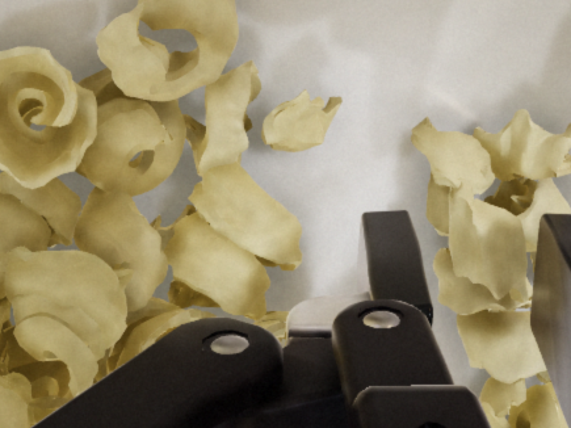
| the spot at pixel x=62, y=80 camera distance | 15.6 centimetres. |
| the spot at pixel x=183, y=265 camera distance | 17.2 centimetres. |
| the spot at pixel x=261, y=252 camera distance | 17.2 centimetres. |
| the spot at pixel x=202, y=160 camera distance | 17.1 centimetres. |
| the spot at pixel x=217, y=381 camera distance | 10.9 centimetres. |
